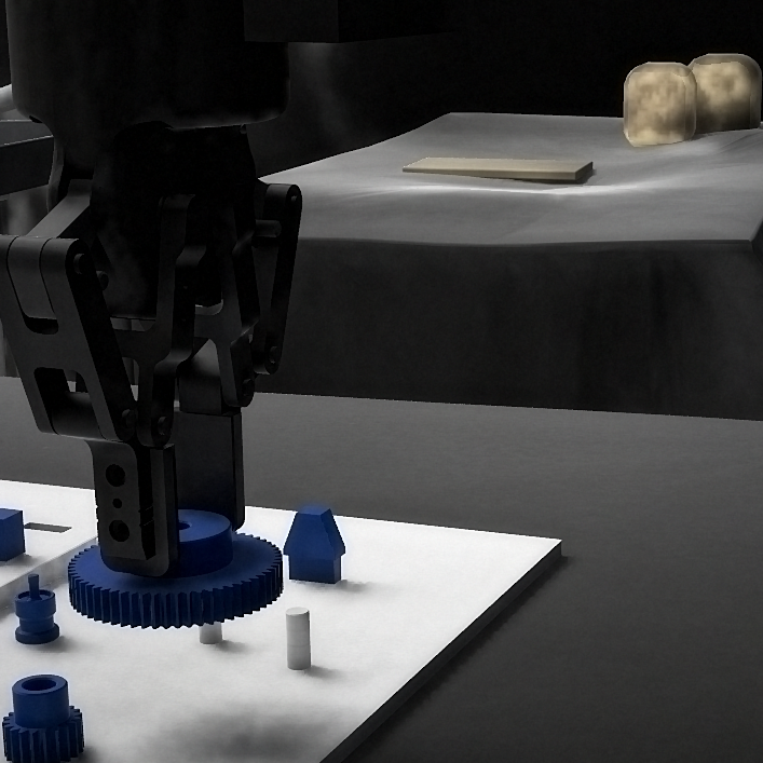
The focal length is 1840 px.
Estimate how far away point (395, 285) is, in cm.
174.5
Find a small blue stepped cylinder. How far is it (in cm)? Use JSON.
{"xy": [36, 607], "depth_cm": 60.8}
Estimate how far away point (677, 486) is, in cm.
81.8
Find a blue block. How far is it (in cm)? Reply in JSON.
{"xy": [323, 539], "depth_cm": 66.5}
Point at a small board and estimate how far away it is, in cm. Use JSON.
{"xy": [484, 165], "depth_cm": 224.9}
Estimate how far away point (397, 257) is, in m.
1.737
